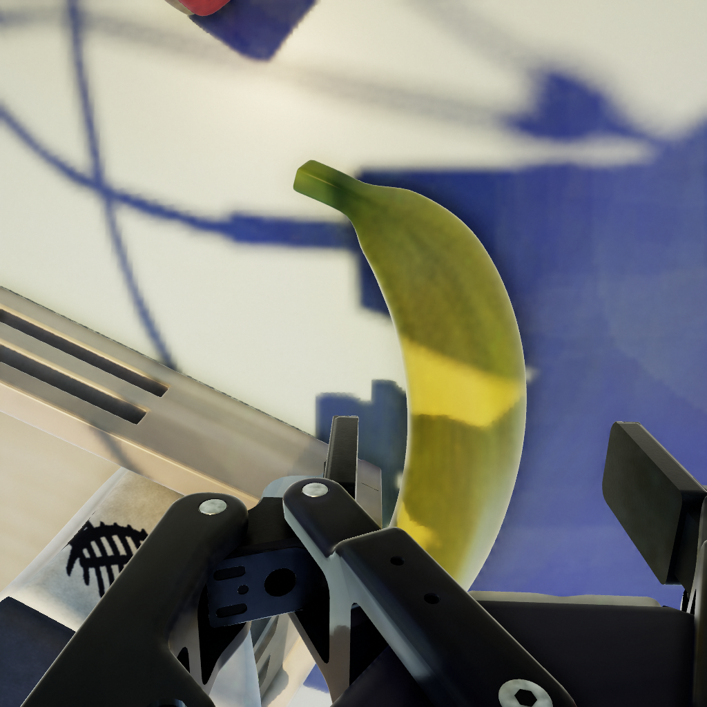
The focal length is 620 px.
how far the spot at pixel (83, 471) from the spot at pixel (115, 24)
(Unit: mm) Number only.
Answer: 149
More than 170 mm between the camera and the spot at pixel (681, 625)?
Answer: Nope
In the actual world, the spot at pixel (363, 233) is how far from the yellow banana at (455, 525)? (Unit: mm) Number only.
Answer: 92
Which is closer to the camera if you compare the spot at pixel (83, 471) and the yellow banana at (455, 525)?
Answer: yellow banana at (455, 525)
